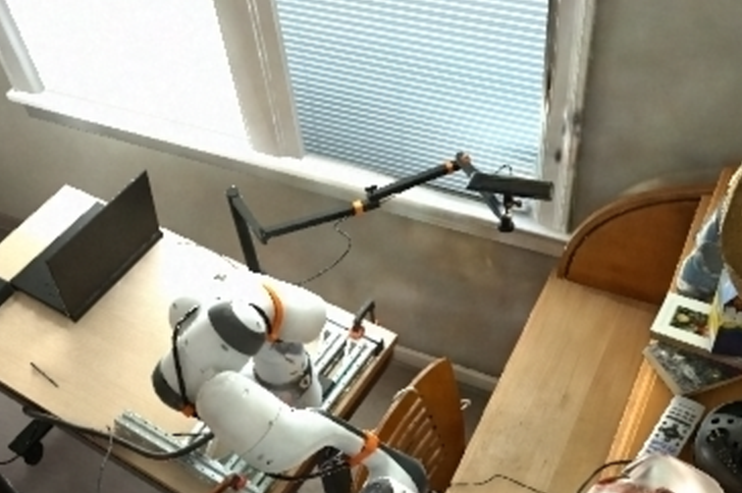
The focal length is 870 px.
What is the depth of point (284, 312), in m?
1.636
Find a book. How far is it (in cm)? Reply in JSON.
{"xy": [671, 361], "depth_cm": 144.6}
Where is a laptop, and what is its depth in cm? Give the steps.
Pixel: (68, 267)
Edges: (40, 304), (151, 193)
Span in pixels = √((151 − 40)² + (304 − 193)²) = 157 px
Real span ≈ 41.4 cm
Distance from the camera = focal length × real span / span in pixels = 870 × 41.4 / 157 = 229.4 cm
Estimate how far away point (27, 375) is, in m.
2.174
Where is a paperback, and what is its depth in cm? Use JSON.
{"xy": [690, 329], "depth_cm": 146.3}
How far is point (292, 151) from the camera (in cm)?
243.6
